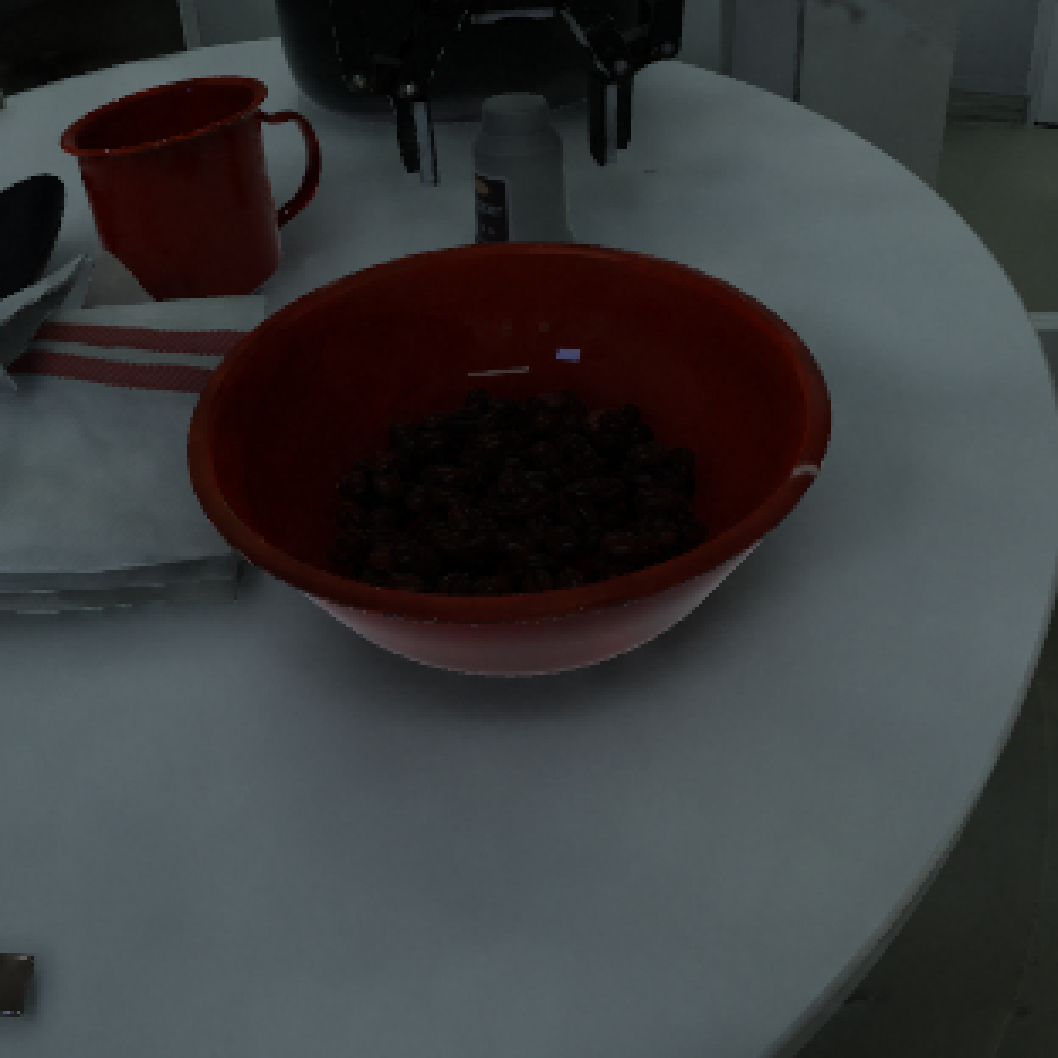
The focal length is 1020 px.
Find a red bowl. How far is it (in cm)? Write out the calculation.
Pixel: (256, 490)
Edges: (187, 457), (824, 457)
Size in the image = 824 - 187 = 637 px
Physical size: about 15.2 cm
Distance from the camera = focal length * physical size / size in the image = 1020 * 15.2 / 637 = 24.3 cm
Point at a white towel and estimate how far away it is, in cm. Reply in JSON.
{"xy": [38, 435], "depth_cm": 27.5}
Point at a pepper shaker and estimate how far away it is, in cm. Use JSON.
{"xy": [503, 181], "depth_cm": 39.0}
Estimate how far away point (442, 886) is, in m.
0.210
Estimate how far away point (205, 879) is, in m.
0.210
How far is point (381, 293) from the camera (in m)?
0.307
